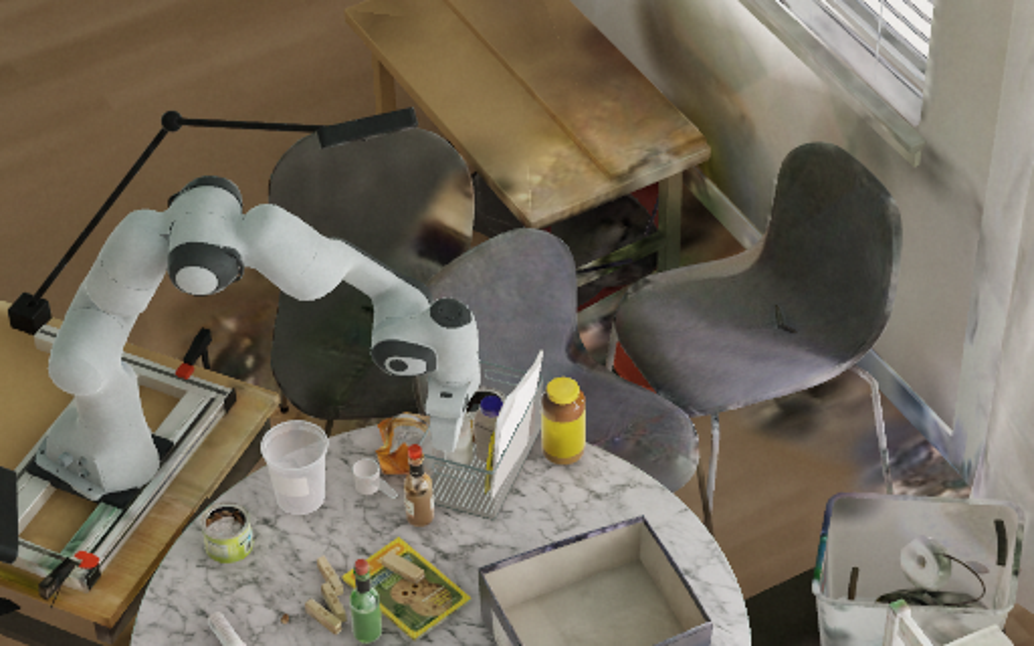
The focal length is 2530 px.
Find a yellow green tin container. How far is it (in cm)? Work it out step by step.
Location: (233, 535)
Edges: (223, 502), (230, 563)
Apparent size = sqrt((230 - 223)^2 + (563 - 502)^2) = 61 px
Real size ≈ 10.7 cm
Depth = focal length * real size / apparent size = 2530 * 10.7 / 61 = 443.8 cm
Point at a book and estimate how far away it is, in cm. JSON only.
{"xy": [410, 600], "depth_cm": 428.8}
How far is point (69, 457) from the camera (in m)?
4.47
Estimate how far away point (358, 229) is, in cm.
525.5
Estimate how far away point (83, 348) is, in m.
4.20
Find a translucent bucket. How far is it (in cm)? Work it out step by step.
Location: (285, 457)
Edges: (287, 422), (314, 510)
Apparent size = sqrt((314 - 287)^2 + (510 - 422)^2) = 92 px
Real size ≈ 16.4 cm
Depth = focal length * real size / apparent size = 2530 * 16.4 / 92 = 451.0 cm
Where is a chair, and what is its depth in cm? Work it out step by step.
Location: (818, 265)
Edges: (614, 319), (886, 328)
Apparent size = sqrt((886 - 614)^2 + (328 - 319)^2) = 272 px
Real size ≈ 55.9 cm
Depth = focal length * real size / apparent size = 2530 * 55.9 / 272 = 520.0 cm
